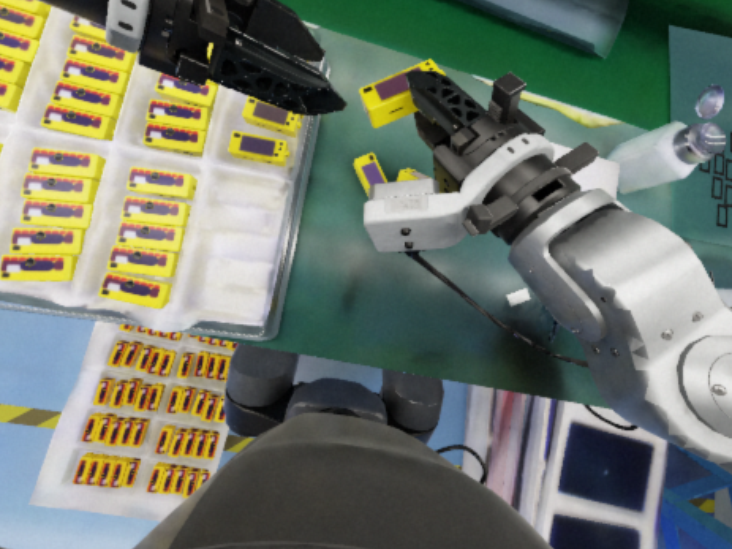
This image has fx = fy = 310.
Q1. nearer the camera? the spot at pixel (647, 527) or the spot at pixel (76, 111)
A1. The spot at pixel (76, 111).

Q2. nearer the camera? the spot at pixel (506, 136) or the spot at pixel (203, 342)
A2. The spot at pixel (506, 136).

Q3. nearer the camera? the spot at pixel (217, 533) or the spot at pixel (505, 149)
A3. The spot at pixel (217, 533).

